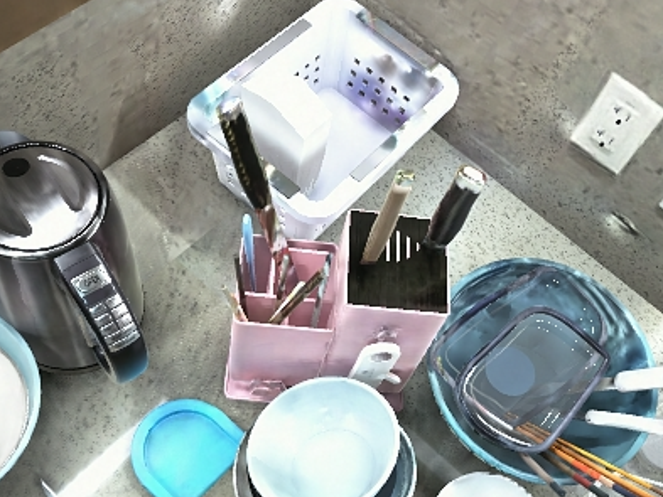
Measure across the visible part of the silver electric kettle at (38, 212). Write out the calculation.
Real size: about 25.6 cm
Edges: (11, 129), (89, 365)
Size in the image = sqrt((89 - 11)^2 + (365 - 129)^2) = 249 px
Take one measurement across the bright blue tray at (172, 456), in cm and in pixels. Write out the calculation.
Real size: about 11.1 cm
Edges: (143, 486), (219, 411)
Size in the image = sqrt((219 - 143)^2 + (486 - 411)^2) = 107 px
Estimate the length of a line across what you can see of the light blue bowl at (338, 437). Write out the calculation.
Real size: about 15.1 cm
Edges: (246, 448), (399, 448)
Size in the image = 399 - 246 = 153 px
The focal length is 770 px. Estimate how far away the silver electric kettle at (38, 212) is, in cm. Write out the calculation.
Distance = focal length * real size / size in the image = 770 * 25.6 / 249 = 79.2 cm
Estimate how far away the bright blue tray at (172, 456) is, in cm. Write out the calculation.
Distance = focal length * real size / size in the image = 770 * 11.1 / 107 = 79.9 cm
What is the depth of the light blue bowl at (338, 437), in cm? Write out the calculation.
Distance = focal length * real size / size in the image = 770 * 15.1 / 153 = 76.0 cm
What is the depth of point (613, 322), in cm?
90.0
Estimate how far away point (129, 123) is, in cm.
94.7
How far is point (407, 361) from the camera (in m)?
0.81
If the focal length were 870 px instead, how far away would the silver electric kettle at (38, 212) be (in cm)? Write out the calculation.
Distance = focal length * real size / size in the image = 870 * 25.6 / 249 = 89.4 cm
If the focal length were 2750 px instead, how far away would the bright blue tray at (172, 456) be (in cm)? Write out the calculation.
Distance = focal length * real size / size in the image = 2750 * 11.1 / 107 = 285.3 cm
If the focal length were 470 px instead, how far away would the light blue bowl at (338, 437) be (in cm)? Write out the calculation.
Distance = focal length * real size / size in the image = 470 * 15.1 / 153 = 46.4 cm
